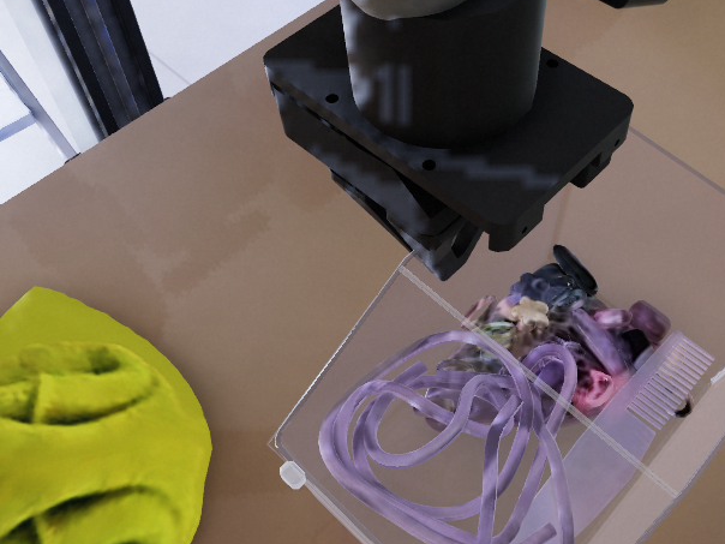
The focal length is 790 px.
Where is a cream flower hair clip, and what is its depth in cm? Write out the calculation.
Location: (523, 310)
Edge pixels: (519, 302), (545, 327)
Span in pixels = sqrt((545 - 519)**2 + (327 - 302)**2) = 36 px
Real span ~ 1.7 cm
Distance = focal length * real span / span in pixels = 790 * 1.7 / 36 = 37.3 cm
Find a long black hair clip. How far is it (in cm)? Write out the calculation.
Location: (581, 273)
Edge pixels: (553, 247), (597, 291)
Span in pixels = sqrt((597 - 553)**2 + (291 - 247)**2) = 62 px
Real span ~ 3.3 cm
Distance = focal length * real span / span in pixels = 790 * 3.3 / 62 = 42.0 cm
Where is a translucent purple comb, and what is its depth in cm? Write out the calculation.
Location: (611, 414)
Edge pixels: (634, 374), (676, 409)
Span in pixels = sqrt((676 - 634)**2 + (409 - 374)**2) = 55 px
Real span ~ 2.4 cm
Distance = focal length * real span / span in pixels = 790 * 2.4 / 55 = 34.5 cm
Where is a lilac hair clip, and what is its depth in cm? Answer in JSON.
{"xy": [581, 318], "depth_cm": 39.1}
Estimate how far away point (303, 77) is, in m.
0.24
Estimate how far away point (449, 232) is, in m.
0.25
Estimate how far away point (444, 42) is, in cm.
19.5
